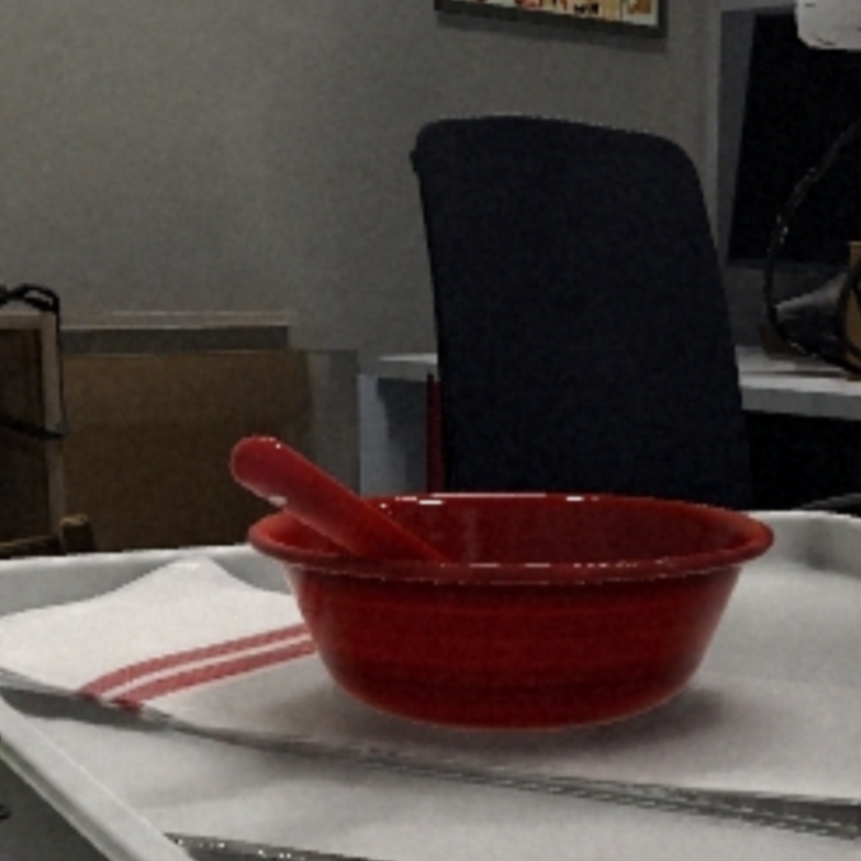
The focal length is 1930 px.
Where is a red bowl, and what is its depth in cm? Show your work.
Location: (603, 572)
Endpoints: (301, 612), (723, 612)
Size in pixels = 723 - 301 = 422 px
Actual size ~ 12.7 cm
Distance from the camera = focal length * actual size / size in pixels = 1930 * 12.7 / 422 = 58.1 cm
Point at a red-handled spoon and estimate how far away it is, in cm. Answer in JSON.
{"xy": [260, 470], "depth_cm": 50.1}
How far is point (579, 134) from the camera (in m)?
2.084
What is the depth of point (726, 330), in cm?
212.6
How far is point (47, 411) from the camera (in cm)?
213.9
